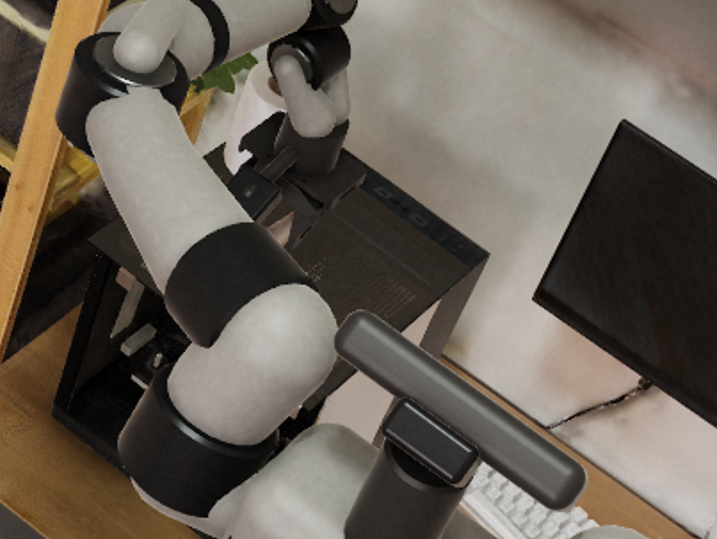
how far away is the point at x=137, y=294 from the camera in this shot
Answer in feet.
6.7
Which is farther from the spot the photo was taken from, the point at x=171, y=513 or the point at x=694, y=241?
point at x=694, y=241
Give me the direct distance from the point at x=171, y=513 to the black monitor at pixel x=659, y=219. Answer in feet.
2.3
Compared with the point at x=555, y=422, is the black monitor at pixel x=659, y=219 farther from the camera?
No
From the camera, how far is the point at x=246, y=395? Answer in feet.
4.4
